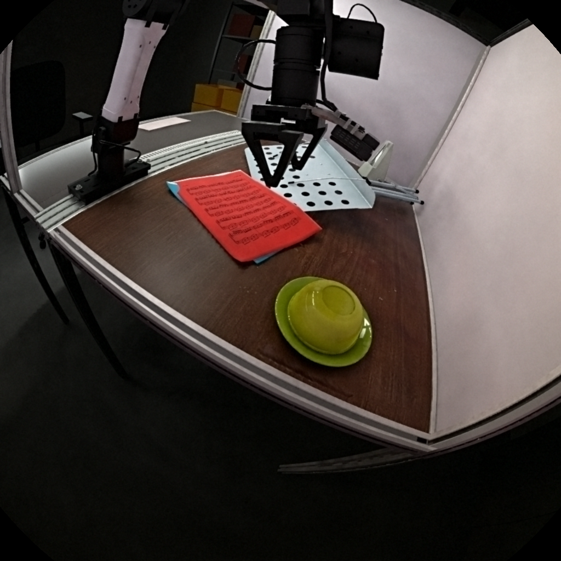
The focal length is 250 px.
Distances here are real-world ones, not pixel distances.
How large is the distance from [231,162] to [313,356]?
608 millimetres

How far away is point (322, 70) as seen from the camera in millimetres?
194

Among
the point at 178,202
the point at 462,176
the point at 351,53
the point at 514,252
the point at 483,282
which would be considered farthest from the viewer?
the point at 462,176

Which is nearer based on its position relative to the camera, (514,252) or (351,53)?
(351,53)

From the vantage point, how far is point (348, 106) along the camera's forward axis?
95.9cm

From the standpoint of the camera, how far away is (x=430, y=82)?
0.719 metres

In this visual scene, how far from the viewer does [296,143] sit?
9.10 inches

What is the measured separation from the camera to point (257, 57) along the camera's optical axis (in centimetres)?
90.5

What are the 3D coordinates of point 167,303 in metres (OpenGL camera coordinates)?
(-0.150, -0.031, -0.306)

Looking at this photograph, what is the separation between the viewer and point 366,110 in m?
0.936

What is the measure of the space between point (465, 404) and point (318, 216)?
1.640ft

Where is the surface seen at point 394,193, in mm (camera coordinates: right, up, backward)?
(413, 315, -800)

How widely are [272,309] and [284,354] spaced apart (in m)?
0.072

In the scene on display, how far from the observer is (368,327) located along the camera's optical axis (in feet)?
1.190

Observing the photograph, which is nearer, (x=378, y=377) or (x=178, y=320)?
(x=178, y=320)

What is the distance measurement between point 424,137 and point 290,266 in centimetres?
104.0

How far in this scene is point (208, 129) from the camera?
871 millimetres
